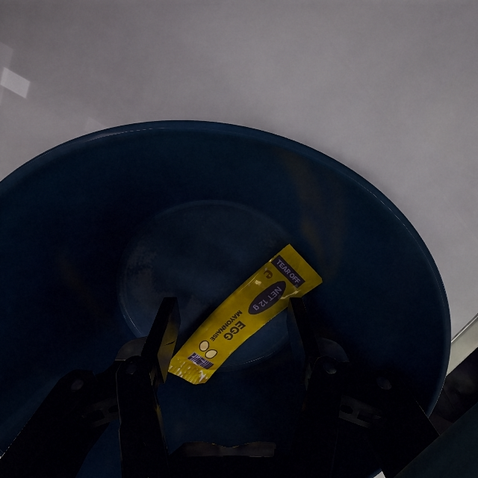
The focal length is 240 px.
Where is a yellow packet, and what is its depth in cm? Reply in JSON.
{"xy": [275, 292], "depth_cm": 13.6}
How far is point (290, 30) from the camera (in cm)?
11.0
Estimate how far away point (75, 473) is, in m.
0.09
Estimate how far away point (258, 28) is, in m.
0.11
